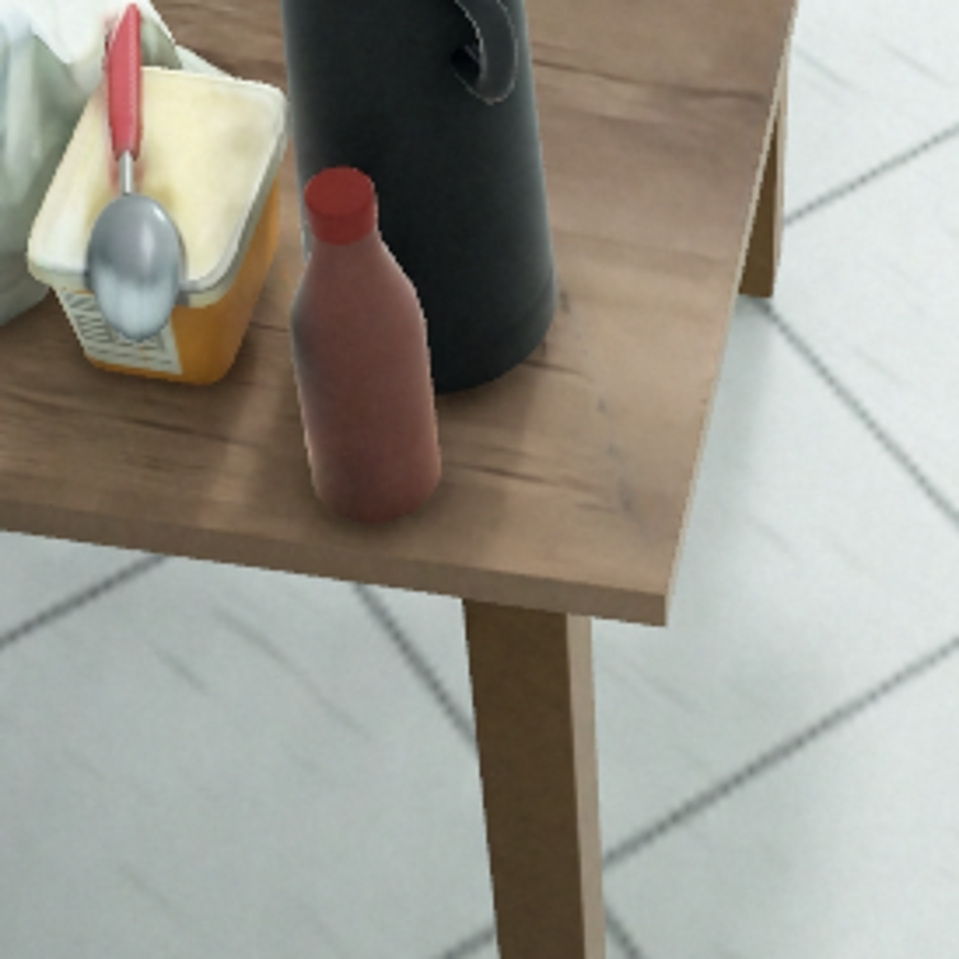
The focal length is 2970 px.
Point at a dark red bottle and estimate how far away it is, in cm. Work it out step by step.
Position in the image: (362, 358)
Opposite edges: (290, 353), (426, 338)
Size in pixels = sqrt((426 - 290)^2 + (353 - 338)^2) = 137 px
Real size: about 5.4 cm
Depth = focal length * real size / size in pixels = 2970 * 5.4 / 137 = 117.1 cm
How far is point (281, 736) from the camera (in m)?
2.074
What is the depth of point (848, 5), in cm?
255.1
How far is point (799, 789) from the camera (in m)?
2.057
